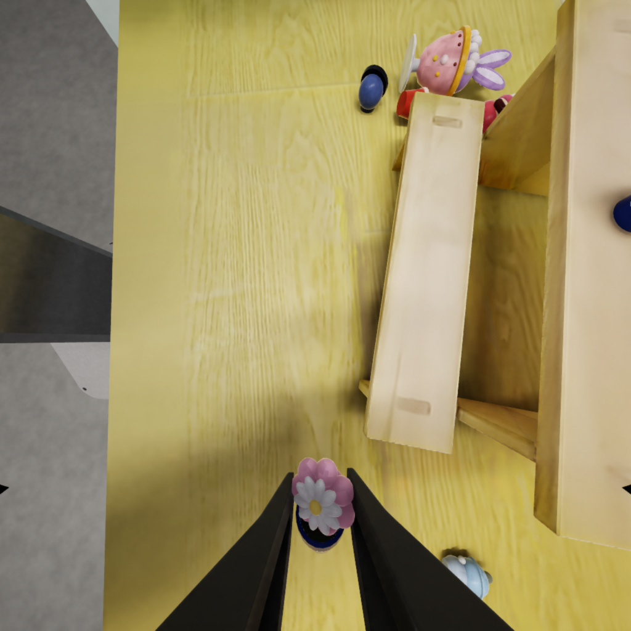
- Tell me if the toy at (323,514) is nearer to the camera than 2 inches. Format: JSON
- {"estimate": false}
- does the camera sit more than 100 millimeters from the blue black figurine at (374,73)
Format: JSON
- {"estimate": true}
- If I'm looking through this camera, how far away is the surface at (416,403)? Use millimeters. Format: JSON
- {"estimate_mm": 142}
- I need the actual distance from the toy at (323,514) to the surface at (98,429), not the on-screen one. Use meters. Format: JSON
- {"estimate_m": 1.332}
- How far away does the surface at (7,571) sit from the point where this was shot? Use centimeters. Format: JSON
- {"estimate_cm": 81.8}
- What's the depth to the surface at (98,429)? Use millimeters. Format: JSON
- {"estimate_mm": 884}
